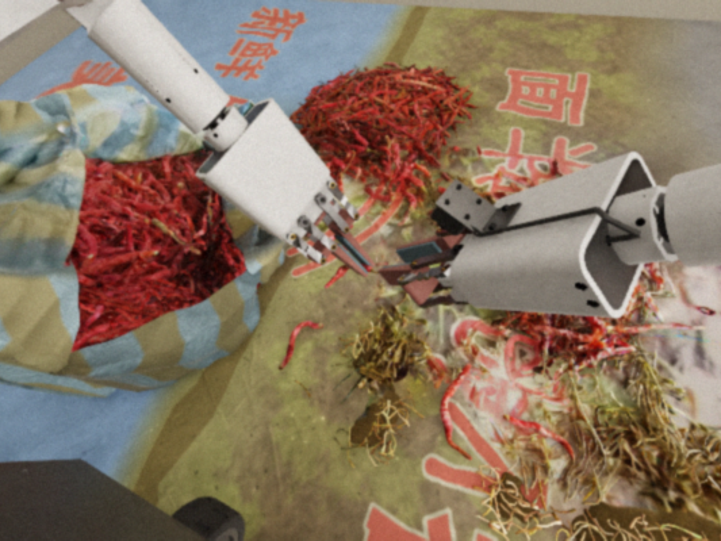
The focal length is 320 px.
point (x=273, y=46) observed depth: 97 cm.
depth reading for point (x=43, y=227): 41 cm.
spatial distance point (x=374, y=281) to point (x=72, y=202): 45 cm.
